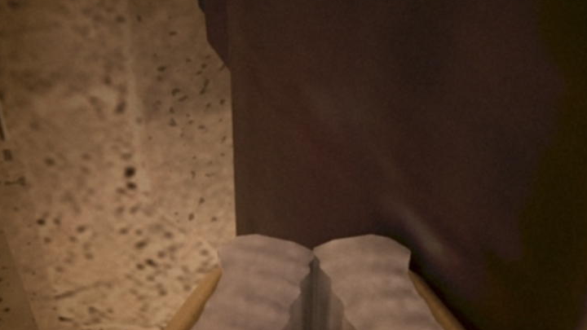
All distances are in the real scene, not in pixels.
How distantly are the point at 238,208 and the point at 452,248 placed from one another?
12.9cm

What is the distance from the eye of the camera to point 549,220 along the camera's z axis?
3.18 inches

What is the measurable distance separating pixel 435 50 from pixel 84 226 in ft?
3.075

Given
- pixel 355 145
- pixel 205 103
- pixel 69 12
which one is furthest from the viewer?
pixel 205 103

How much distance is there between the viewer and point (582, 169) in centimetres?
7.4

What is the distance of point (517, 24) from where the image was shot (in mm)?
79

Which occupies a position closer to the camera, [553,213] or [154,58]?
[553,213]

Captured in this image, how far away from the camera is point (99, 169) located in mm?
923

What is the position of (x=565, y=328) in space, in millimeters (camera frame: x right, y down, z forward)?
(34, 21, 82)

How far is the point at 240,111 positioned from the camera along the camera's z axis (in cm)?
19.6

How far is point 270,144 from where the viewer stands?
0.177 meters

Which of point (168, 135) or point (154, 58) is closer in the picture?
point (154, 58)

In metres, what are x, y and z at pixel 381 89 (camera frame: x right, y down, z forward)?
(0.015, -0.013, 0.113)

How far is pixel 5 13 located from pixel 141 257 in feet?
1.451

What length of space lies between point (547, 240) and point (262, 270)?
0.042 metres

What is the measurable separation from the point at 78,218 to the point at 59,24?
301 millimetres

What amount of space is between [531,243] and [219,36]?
0.601 m

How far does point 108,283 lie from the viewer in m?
1.046

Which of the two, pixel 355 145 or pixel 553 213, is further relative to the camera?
pixel 355 145

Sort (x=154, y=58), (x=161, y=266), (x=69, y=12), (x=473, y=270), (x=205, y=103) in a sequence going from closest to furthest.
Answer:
(x=473, y=270) → (x=69, y=12) → (x=154, y=58) → (x=205, y=103) → (x=161, y=266)

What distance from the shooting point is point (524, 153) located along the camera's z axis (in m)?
0.082

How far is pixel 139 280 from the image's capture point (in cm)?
106.8

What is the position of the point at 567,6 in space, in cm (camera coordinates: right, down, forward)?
(3.0, -1.7, 7.1)
